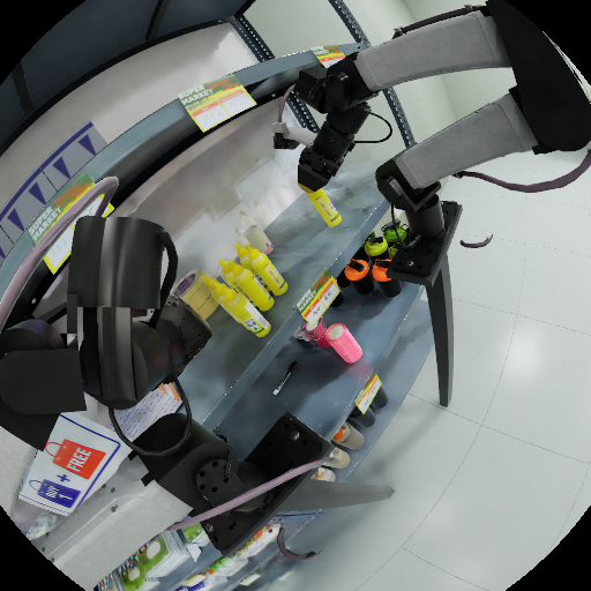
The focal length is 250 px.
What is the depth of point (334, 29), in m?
0.81
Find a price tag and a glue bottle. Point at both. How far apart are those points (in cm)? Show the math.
Price tag: pixel (308, 301), depth ≈ 45.5 cm
Glue bottle: pixel (275, 284), depth ≈ 47.2 cm
Gap across the image ≈ 7.0 cm
Depth gap = 47.2 − 45.5 = 1.7 cm
Total distance = √(gap across the image² + depth gap²) = √(7.0² + 1.7²) = 7.2 cm
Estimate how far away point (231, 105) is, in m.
0.27
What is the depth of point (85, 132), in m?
0.31
